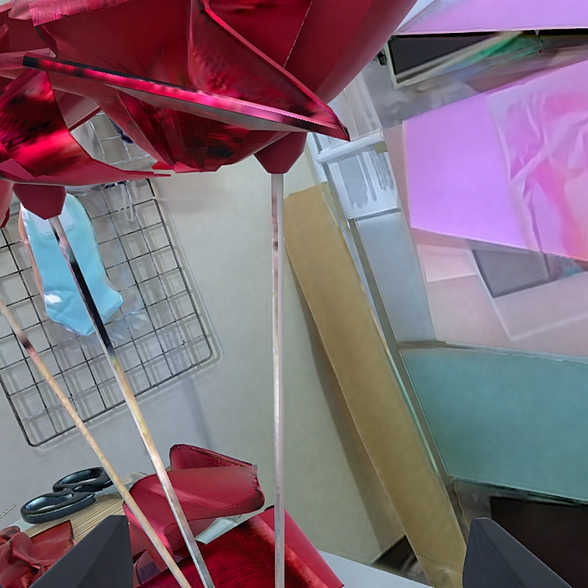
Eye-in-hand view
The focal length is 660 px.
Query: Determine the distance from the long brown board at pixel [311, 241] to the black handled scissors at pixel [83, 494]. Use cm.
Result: 81.4 cm
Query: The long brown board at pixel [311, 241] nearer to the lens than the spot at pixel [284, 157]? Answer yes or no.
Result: no
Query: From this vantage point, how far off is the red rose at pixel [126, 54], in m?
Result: 0.098 m
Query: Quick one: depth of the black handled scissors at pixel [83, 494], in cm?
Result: 49.2 cm
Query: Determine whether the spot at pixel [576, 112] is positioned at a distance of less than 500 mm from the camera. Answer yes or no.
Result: no
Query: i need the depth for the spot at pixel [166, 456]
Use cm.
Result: 115.2 cm
